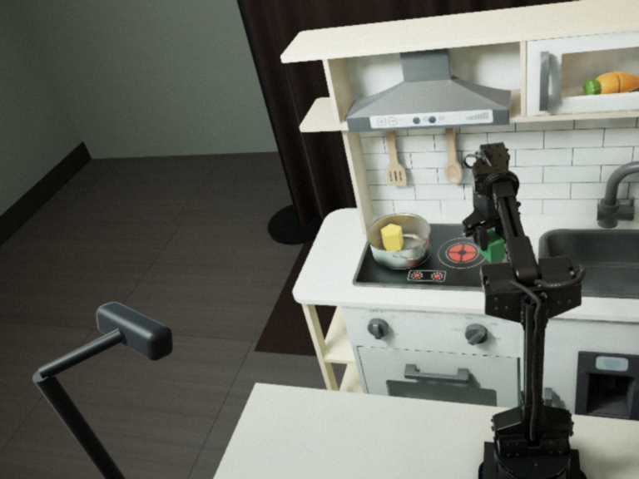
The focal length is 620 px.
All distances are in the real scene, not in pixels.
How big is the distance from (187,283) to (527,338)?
1.646m

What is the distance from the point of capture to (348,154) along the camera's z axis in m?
1.159

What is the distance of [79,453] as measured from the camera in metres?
1.678

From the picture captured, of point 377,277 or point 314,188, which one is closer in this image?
point 377,277

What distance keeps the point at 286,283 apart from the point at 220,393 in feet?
1.512

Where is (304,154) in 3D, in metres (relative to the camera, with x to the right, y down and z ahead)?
(-0.054, -0.302, 2.183)

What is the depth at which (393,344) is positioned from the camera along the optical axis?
1172 millimetres

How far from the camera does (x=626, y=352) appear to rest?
40.27 inches

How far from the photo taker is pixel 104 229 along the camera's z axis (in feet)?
8.525

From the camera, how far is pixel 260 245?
89.68 inches

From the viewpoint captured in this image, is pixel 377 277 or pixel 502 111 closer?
pixel 502 111

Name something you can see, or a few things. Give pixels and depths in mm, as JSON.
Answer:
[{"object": "faucet", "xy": [631, 170], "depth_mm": 1049}, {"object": "wooden spoon", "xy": [452, 175], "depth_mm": 1188}, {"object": "door", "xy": [559, 69], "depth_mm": 930}, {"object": "pot", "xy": [408, 253], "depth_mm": 1124}, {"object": "yellow block", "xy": [391, 234], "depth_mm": 1178}, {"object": "wooden slotted spatula", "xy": [390, 135], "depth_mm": 1167}]

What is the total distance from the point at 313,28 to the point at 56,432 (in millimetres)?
1397

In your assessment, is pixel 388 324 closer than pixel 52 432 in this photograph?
Yes

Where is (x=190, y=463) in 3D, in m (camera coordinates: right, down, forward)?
(-0.331, 0.574, 1.580)

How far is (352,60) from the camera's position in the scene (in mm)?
1121

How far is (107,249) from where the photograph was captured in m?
2.469

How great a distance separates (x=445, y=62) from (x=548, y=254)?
16.15 inches
